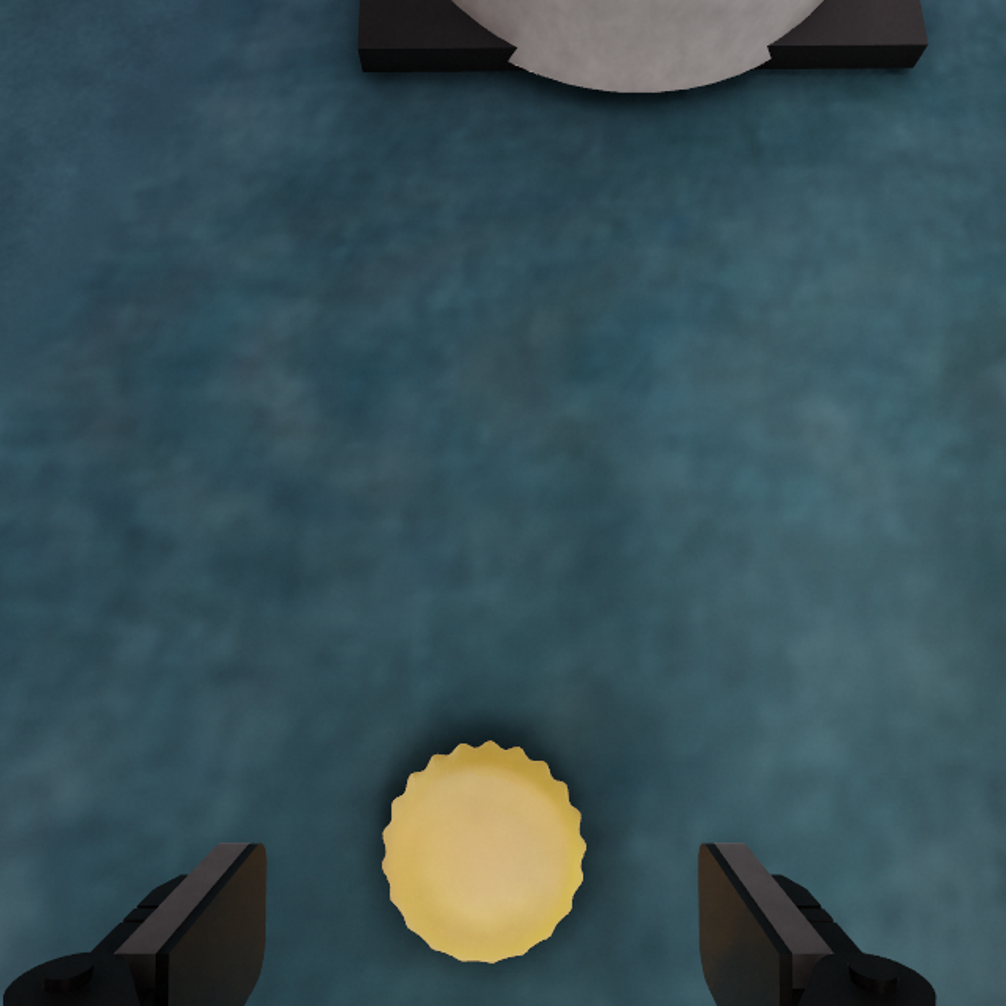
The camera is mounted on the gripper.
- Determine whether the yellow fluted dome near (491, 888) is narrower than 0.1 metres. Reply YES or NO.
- YES
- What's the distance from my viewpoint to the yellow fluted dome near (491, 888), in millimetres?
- Close to 160 millimetres.
